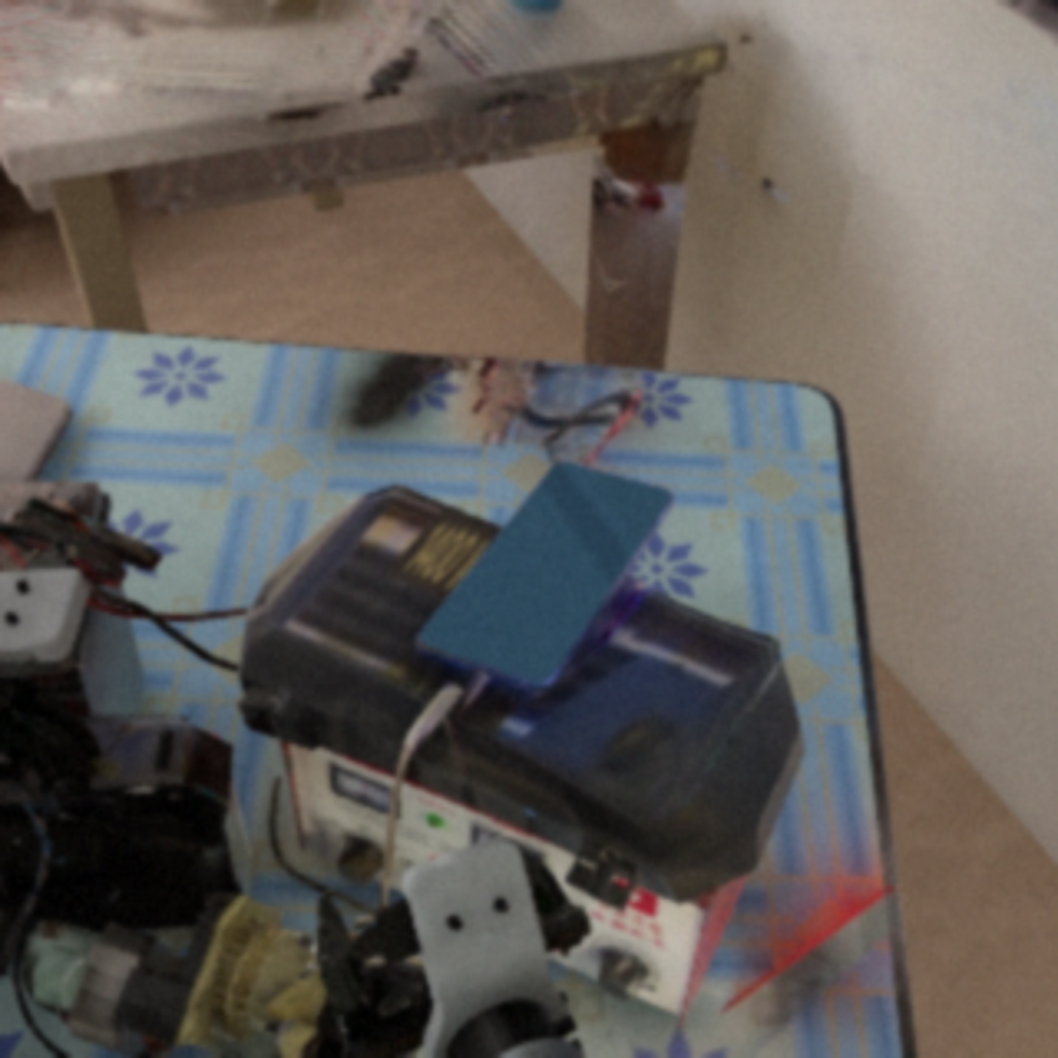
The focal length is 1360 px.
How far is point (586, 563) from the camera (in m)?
0.83
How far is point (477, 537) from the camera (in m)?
0.85
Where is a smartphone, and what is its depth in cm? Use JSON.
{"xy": [550, 567], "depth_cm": 82.7}
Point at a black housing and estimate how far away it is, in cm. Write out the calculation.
Position in the image: (689, 729)
Edge pixels: (261, 586), (779, 810)
Size in pixels = sqrt((779 - 261)^2 + (810 - 586)^2) = 564 px
True size: about 33.4 cm
Depth = focal length * true size / size in pixels = 1360 * 33.4 / 564 = 80.5 cm
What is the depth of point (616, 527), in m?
0.85
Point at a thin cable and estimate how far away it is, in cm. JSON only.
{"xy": [411, 748], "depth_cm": 73.9}
